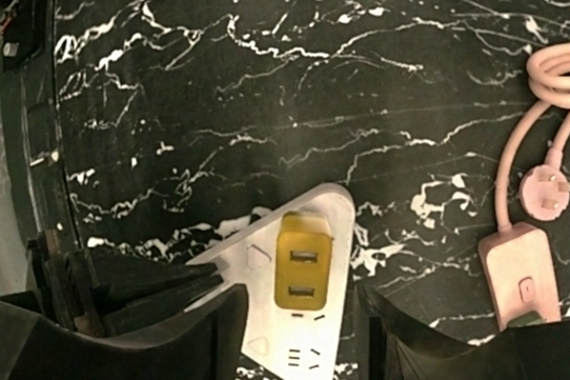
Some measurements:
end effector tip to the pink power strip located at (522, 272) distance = 14 centimetres
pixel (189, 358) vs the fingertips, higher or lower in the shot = Lower
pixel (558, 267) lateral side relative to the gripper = Right
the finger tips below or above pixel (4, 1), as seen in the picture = Below
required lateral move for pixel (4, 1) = Left
